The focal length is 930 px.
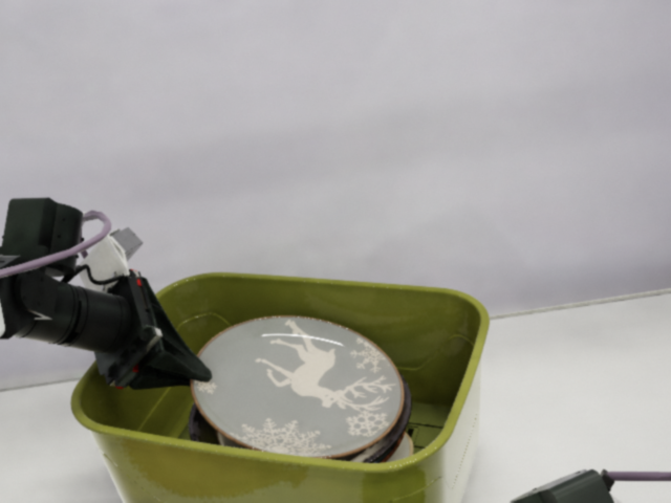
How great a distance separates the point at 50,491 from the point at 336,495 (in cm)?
39.7

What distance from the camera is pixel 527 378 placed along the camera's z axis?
3.610ft

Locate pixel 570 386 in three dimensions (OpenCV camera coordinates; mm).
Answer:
(273, 156, 1079)

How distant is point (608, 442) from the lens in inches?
39.07

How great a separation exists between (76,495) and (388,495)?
413mm

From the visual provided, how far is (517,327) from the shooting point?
46.88 inches

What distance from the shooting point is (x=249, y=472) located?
2.716 ft

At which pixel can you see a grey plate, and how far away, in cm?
(339, 373), 97.9 cm

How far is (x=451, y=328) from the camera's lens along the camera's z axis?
99.6 cm

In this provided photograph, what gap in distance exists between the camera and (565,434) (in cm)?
101.2

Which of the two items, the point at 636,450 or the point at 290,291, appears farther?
the point at 290,291

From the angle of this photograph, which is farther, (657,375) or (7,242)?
(657,375)

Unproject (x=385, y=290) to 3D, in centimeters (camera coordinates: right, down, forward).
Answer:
(5.4, 4.3, 100.6)

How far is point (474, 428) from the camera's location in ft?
3.121

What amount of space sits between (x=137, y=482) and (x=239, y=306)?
10.06 inches

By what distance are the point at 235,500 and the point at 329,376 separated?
0.173m

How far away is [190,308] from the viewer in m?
1.083

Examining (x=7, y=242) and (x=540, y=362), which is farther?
(x=540, y=362)
